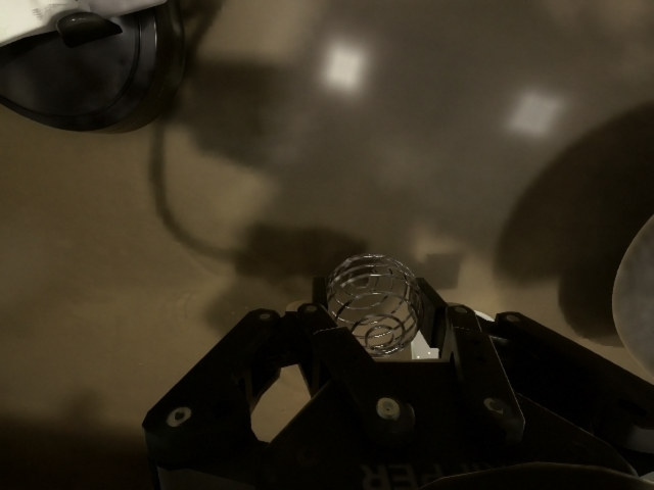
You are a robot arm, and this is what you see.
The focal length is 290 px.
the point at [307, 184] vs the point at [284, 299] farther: the point at [284, 299]
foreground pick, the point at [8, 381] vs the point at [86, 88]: the point at [86, 88]
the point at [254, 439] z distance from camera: 7.2 cm
